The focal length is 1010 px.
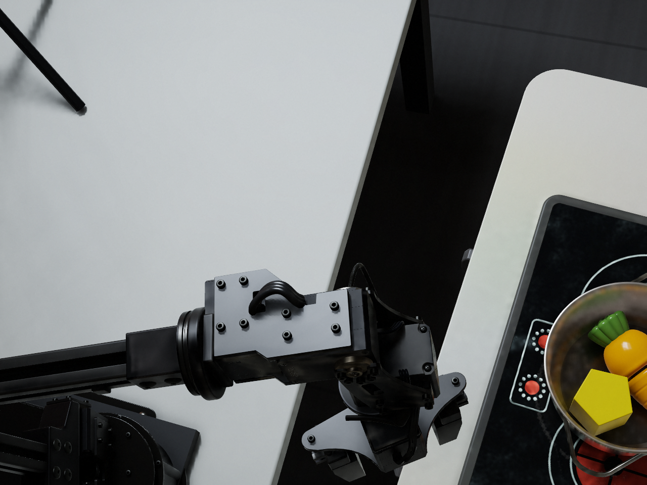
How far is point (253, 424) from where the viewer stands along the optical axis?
895 millimetres

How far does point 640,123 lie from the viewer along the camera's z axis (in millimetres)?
827

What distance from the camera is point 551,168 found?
2.698 feet

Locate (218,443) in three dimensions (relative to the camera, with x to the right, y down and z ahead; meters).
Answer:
(-0.093, 0.177, 0.893)

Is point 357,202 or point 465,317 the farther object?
point 357,202

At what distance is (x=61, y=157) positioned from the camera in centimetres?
102.3

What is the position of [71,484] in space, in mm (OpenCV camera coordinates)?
(-186, 178, 747)

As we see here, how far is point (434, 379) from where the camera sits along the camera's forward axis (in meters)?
0.52

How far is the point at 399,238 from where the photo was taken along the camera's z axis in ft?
4.66

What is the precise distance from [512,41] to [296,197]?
2.208 feet

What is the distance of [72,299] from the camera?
3.161ft

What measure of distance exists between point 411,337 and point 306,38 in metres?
0.58

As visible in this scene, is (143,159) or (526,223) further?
(143,159)

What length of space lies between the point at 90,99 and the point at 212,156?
151 mm

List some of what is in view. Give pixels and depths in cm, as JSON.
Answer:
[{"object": "yellow block", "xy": [603, 402], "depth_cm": 70.3}]

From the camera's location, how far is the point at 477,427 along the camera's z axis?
75.0 centimetres

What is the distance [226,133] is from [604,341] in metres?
0.45

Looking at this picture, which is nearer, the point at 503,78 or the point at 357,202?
the point at 357,202
